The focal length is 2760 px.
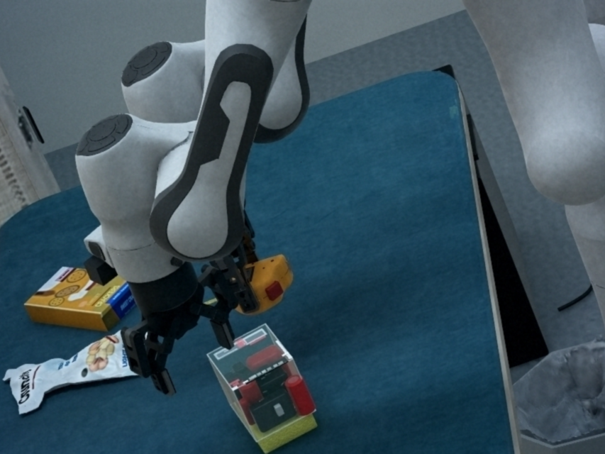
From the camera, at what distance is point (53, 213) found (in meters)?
3.940

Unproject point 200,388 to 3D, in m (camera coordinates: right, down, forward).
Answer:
(-0.126, 0.199, 3.402)

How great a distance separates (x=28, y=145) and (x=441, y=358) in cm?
96.3

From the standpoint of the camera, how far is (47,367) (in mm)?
3542

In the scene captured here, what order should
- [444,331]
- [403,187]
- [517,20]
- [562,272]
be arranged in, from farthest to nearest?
[562,272], [403,187], [444,331], [517,20]

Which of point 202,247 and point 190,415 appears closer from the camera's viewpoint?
point 202,247

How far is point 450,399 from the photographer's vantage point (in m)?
3.185

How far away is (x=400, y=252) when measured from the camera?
350.0 centimetres

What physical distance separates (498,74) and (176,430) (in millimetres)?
732

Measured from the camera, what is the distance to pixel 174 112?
10.428ft

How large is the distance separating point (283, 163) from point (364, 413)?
671 millimetres

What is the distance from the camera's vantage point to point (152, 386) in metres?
3.446

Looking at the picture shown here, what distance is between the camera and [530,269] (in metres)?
4.744

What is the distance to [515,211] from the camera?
492.1 centimetres

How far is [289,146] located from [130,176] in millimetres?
901

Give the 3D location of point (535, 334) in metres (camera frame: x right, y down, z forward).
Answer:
(0.380, 0.175, 4.478)
